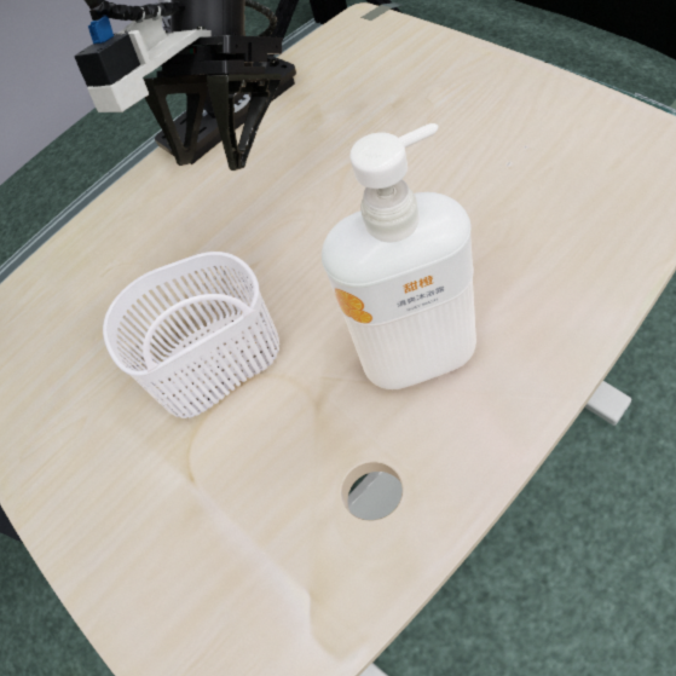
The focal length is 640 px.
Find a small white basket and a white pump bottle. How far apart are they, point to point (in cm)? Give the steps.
Small white basket: at (167, 368), depth ≈ 48.2 cm
White pump bottle: at (414, 315), depth ≈ 44.4 cm
Difference across the image ≈ 19.6 cm
Depth difference = 48.2 − 44.4 = 3.8 cm
Distance = √(difference across the image² + depth difference²) = √(19.6² + 3.8²) = 20.0 cm
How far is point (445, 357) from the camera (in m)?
0.505
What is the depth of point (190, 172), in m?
0.748
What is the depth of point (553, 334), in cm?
53.6
